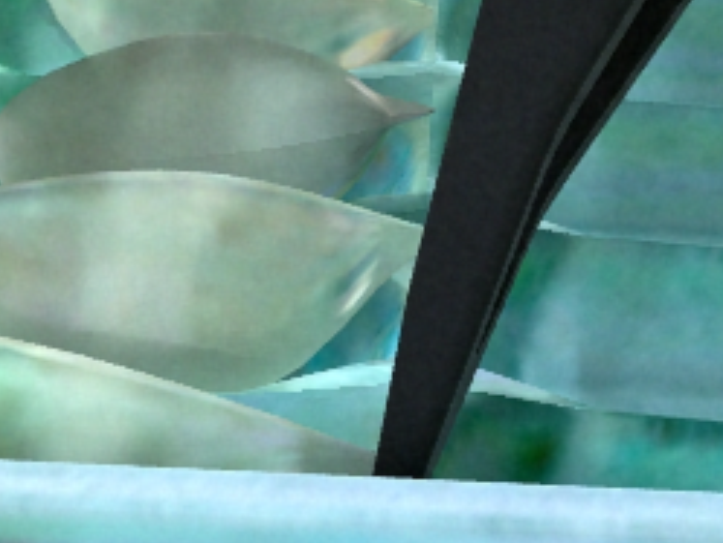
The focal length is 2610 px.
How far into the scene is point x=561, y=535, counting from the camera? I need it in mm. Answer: About 189 millimeters from the camera.
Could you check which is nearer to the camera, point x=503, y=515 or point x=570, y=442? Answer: The nearer one is point x=503, y=515.
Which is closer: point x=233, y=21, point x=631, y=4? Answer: Point x=631, y=4.
